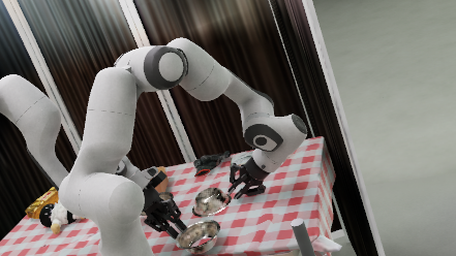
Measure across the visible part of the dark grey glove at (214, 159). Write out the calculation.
Actual span ~ 13.3 cm
Opposite edges: (196, 169), (229, 153)
Apparent span = sqrt((229 - 196)**2 + (169 - 153)**2) = 37 px
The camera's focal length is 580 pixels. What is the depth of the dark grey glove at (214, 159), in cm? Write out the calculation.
Depth = focal length * actual span / apparent span = 580 * 13.3 / 37 = 208.5 cm
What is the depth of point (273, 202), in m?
1.741
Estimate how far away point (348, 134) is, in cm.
181.8
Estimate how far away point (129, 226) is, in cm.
128.9
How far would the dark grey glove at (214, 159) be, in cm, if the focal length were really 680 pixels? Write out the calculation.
Depth = focal length * actual span / apparent span = 680 * 13.3 / 37 = 244.4 cm
